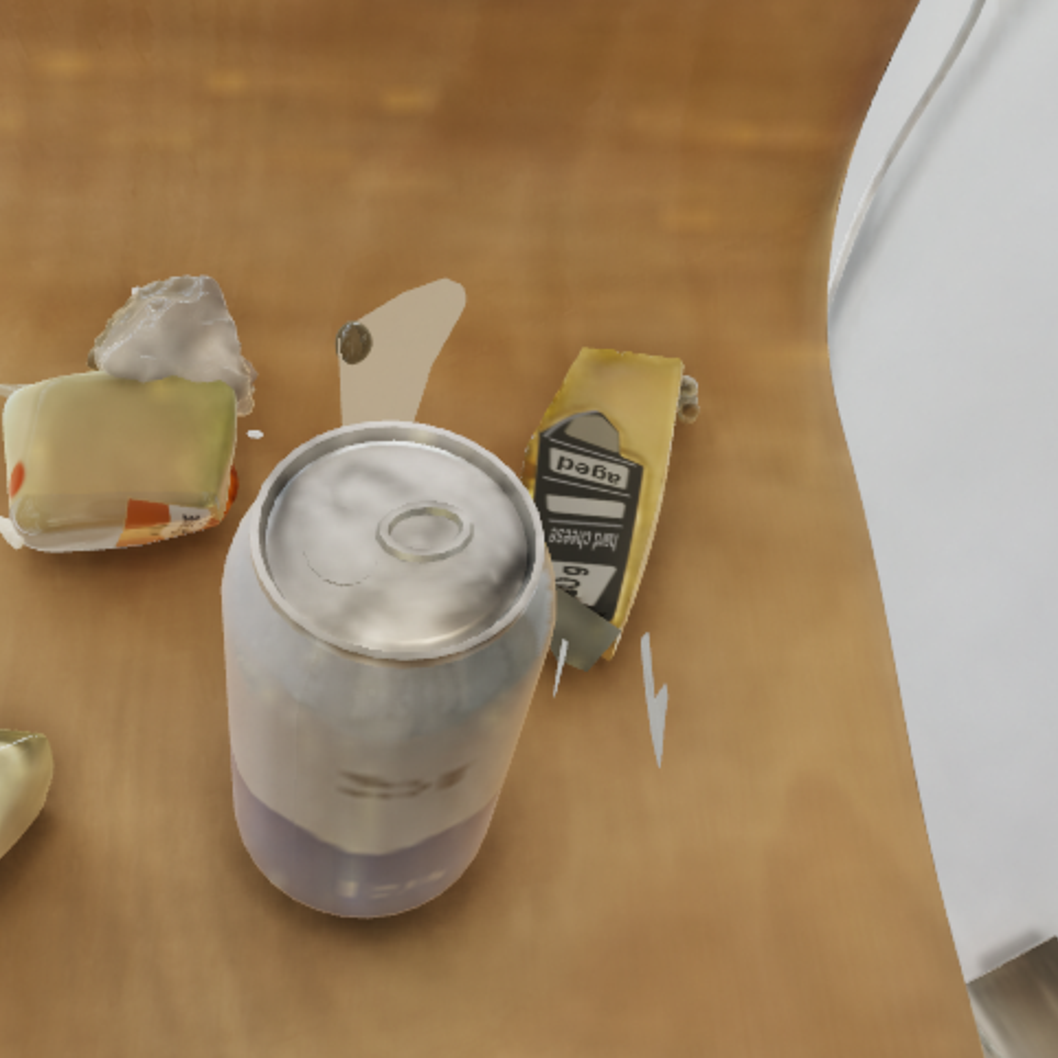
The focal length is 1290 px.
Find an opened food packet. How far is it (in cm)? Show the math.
Position in the image: (150, 479)
Opposite edges: (2, 422), (254, 405)
Size in pixels = √((254 − 2)² + (422 − 405)²) = 253 px
Real size ≈ 6.6 cm
Distance from the camera = focal length × real size ÷ size in pixels = 1290 × 6.6 ÷ 253 = 33.7 cm
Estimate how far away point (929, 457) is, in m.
0.813
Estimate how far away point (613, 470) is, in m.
0.372
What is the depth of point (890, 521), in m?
0.867
